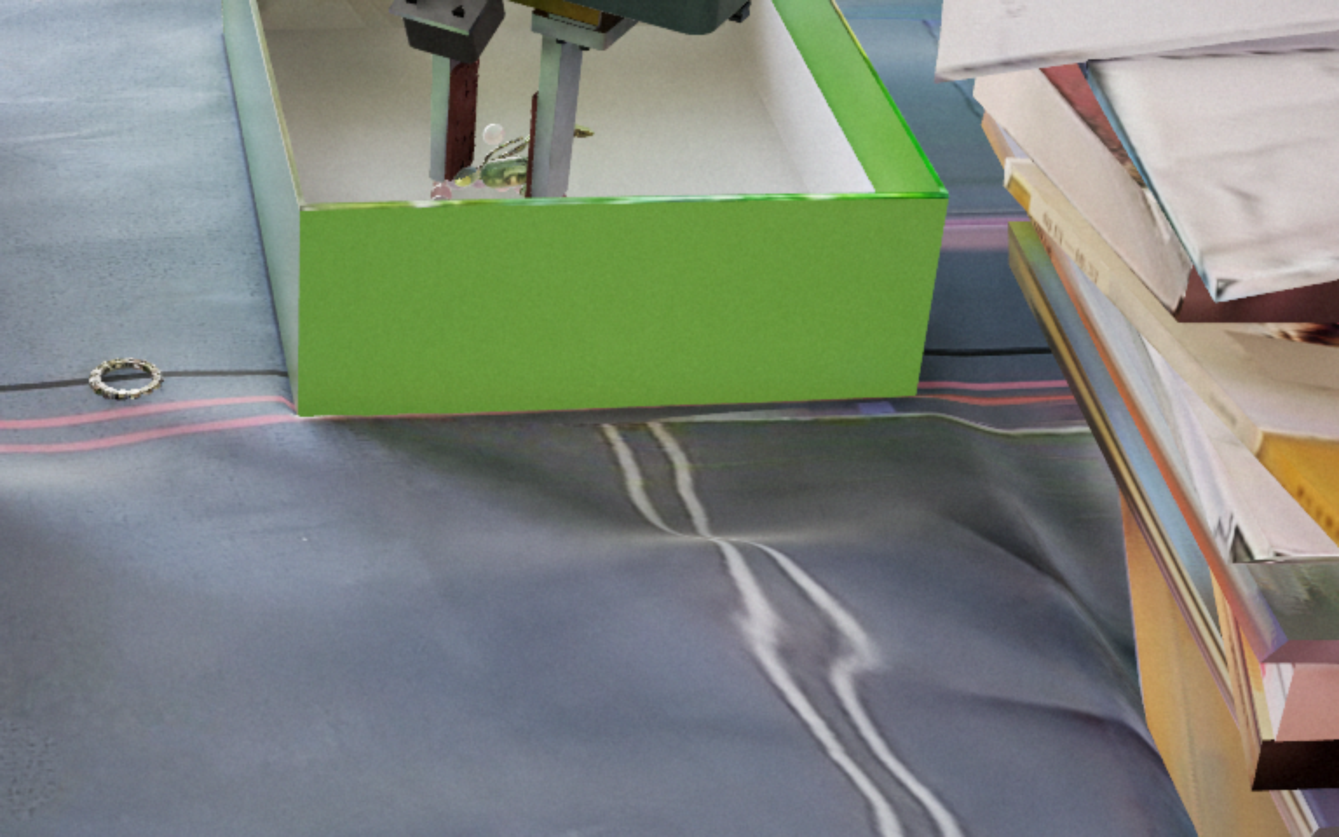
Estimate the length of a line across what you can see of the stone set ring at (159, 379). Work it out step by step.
Physical span ≈ 2.3 cm
Edge pixels: (89, 379), (163, 379)
Span in the image = 163 - 89 = 74 px
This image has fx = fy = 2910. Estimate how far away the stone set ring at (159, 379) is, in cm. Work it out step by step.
Distance = focal length × physical span / span in the image = 2910 × 2.3 / 74 = 90.4 cm
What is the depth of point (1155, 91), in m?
0.740
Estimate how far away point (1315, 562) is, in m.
0.707
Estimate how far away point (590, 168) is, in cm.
105.7
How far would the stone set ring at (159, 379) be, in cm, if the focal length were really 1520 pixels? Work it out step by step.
Distance = focal length × physical span / span in the image = 1520 × 2.3 / 74 = 47.2 cm
